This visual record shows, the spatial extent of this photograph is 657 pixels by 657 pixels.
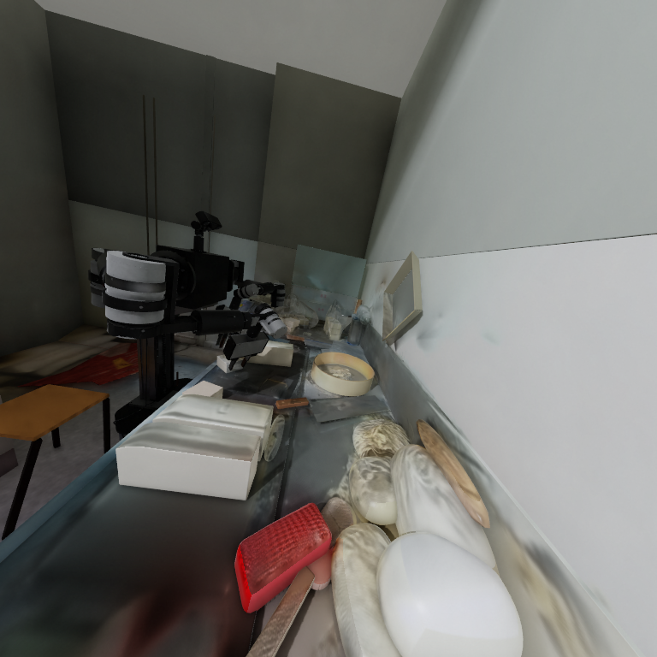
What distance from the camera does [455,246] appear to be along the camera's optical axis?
642 mm

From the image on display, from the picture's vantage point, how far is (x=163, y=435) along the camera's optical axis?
406 millimetres

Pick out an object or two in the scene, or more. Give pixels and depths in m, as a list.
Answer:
- white bag [415,606]: 0.266 m
- small food bag [362,481]: 0.481 m
- red packaging [125,358]: 2.080 m
- red rectangular utensil [309,535]: 0.359 m
- wooden stool [33,421]: 0.871 m
- white rectangular block [227,457]: 0.388 m

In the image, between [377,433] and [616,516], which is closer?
[616,516]

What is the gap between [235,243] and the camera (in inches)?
85.56

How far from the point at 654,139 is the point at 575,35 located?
34.0 cm

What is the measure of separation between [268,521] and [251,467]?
10.7cm

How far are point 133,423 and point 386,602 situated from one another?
135.9 centimetres

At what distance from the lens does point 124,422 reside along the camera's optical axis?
1.07 metres

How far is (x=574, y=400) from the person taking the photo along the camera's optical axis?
29.8 cm

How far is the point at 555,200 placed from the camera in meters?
0.37

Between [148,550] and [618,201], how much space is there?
0.87m

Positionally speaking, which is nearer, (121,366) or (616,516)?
(616,516)

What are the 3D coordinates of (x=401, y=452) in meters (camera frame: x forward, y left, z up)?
(0.511, -0.181, -0.308)

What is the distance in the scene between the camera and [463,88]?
0.77 metres

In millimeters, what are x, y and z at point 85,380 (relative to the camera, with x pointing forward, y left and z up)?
(1693, 1999, -425)

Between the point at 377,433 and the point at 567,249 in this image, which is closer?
the point at 567,249

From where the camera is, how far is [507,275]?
44.3 centimetres
